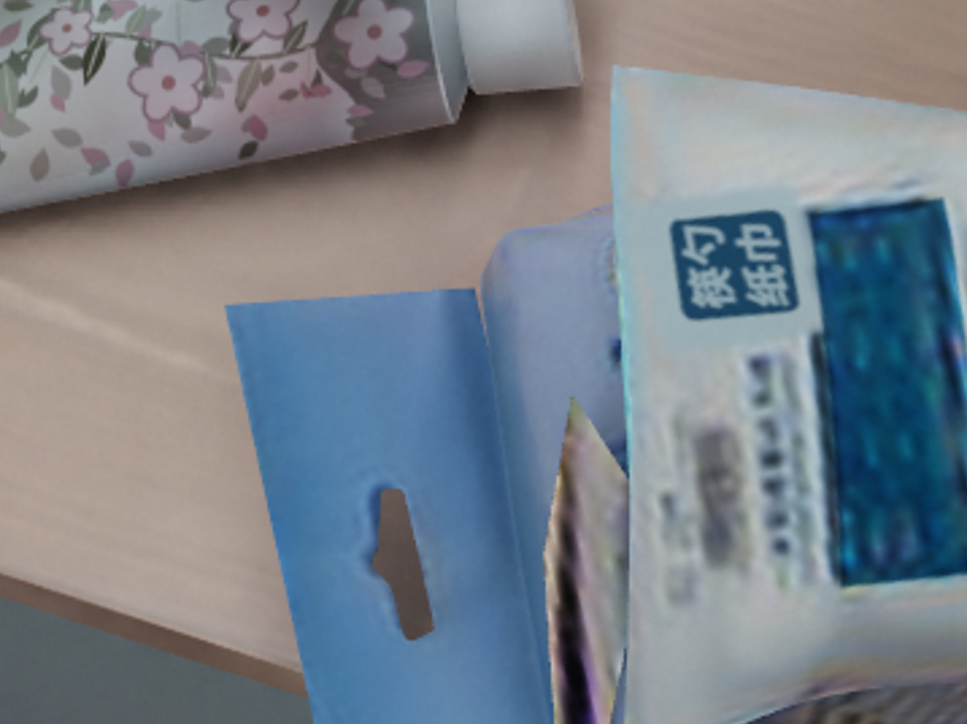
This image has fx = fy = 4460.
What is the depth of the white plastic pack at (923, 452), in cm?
74.6
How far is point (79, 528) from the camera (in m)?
0.86
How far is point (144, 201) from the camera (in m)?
0.88
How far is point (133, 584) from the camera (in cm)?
85.3
